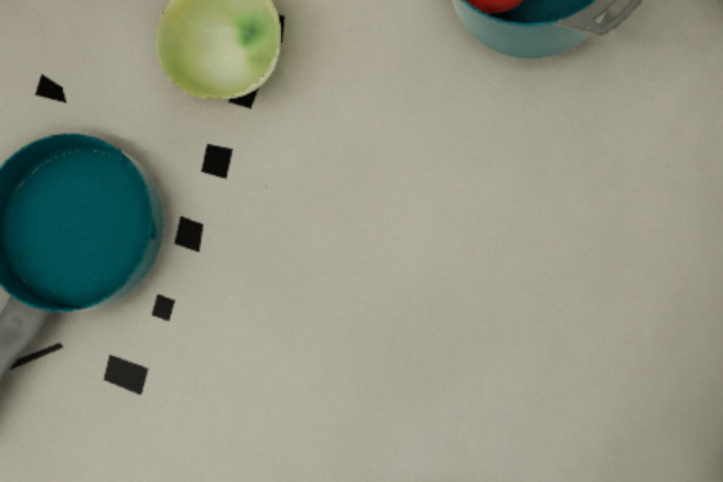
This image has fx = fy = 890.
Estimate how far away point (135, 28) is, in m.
0.600
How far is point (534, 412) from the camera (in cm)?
55.9
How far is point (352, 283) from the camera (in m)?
0.574
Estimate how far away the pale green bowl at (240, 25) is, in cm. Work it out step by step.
Real size ~ 7.6 cm
Opposite edges: (156, 37), (280, 37)
Size in pixels = 280 - 156 = 124 px
Depth = focal length * real size / size in pixels = 890 * 7.6 / 124 = 54.5 cm
